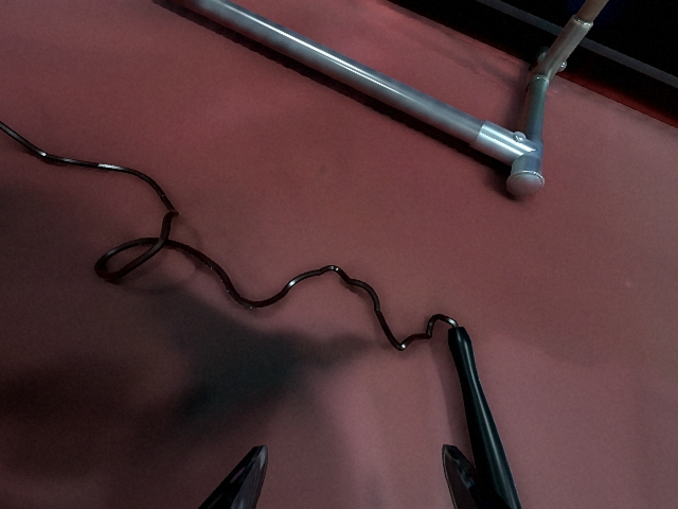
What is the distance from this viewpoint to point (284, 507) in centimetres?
14.7

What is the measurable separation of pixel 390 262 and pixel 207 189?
167 millimetres

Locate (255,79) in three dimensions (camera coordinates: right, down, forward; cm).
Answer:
(-9.0, -19.7, 30.2)

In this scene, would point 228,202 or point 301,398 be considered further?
point 228,202

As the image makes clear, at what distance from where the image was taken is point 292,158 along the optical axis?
0.257 metres

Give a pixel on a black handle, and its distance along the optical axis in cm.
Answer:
[478, 411], 15.6 cm

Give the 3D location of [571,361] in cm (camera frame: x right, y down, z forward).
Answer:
(18.9, 8.6, 19.7)

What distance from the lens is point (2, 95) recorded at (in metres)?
0.250

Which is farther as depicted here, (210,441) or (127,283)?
(127,283)

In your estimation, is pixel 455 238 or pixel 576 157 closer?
pixel 455 238

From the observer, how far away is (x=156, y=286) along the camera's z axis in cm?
19.2

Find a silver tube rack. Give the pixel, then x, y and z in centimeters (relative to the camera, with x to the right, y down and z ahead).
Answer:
[225, 13], at (-12.5, -27.2, 30.6)

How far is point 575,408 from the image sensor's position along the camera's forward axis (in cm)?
18.2

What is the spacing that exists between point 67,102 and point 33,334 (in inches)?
8.33

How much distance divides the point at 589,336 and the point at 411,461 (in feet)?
0.608

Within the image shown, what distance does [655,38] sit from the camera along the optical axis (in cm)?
34.9

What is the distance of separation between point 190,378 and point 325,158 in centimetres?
21.1

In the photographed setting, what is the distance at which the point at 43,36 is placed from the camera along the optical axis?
290 mm

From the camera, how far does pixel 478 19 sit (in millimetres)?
393

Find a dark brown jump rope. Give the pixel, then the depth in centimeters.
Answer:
(408, 340), 17.4 centimeters
